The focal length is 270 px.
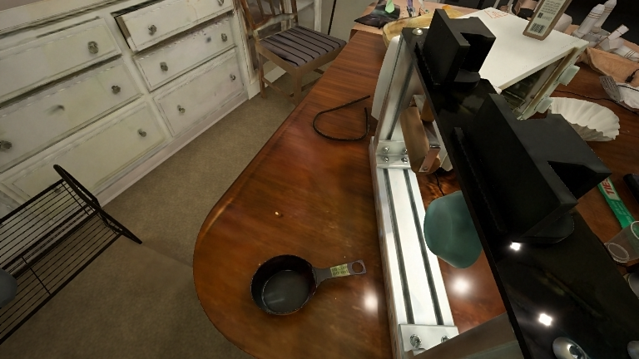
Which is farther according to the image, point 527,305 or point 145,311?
point 145,311

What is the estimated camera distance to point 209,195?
1.462m

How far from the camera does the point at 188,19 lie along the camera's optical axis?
1.347 meters

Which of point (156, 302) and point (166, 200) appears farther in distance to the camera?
point (166, 200)

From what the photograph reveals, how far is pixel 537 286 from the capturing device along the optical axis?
0.156 meters

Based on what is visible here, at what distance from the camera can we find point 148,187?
4.876ft

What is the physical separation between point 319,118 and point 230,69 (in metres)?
1.393

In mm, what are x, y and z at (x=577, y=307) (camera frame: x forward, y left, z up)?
(149, -143, -71)

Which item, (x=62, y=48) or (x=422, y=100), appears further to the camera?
(x=62, y=48)

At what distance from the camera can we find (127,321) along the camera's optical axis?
1060 mm

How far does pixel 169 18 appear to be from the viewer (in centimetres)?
126.4

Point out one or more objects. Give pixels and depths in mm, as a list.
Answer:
- chair (288, 45): 1674 mm
- drawer (168, 65): 1402 mm

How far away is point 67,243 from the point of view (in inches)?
49.70

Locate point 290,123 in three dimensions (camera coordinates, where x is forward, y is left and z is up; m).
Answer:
(0.660, 0.071, 0.138)

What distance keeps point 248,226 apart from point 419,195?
31.1 cm

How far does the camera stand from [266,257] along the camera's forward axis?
439 millimetres

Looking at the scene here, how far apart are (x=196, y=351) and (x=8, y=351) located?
684mm

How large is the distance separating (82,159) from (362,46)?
1.330 metres
